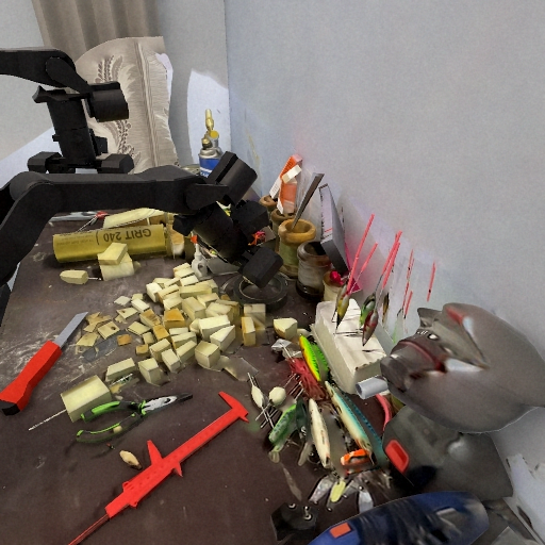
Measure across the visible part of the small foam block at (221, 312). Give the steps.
Actual span ≈ 4.9 cm
Opposite edges: (206, 309), (232, 315)
Span in the image = √((232 - 206)² + (315 - 309)²) = 27 px
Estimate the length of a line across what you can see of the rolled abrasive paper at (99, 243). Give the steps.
Actual span ≈ 23.4 cm
Opposite edges: (54, 249), (164, 236)
Span in the image = √((164 - 54)² + (249 - 236)²) = 111 px
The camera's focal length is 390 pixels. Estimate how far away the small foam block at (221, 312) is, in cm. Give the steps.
Distance from the camera = focal length × actual span / span in the image = 390 × 4.9 / 27 = 70.8 cm
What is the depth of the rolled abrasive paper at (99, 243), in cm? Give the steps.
Distance from the camera = focal length × actual span / span in the image = 390 × 23.4 / 111 = 82.2 cm
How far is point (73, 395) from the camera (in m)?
0.559
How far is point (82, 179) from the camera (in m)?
0.433
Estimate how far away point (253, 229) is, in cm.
64.7
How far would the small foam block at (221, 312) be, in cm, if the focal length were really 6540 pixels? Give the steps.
Distance from the camera = focal length × actual span / span in the image = 6540 × 4.9 / 27 = 1186.9 cm
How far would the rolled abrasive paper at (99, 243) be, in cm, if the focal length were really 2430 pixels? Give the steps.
Distance from the camera = focal length × actual span / span in the image = 2430 × 23.4 / 111 = 512.3 cm
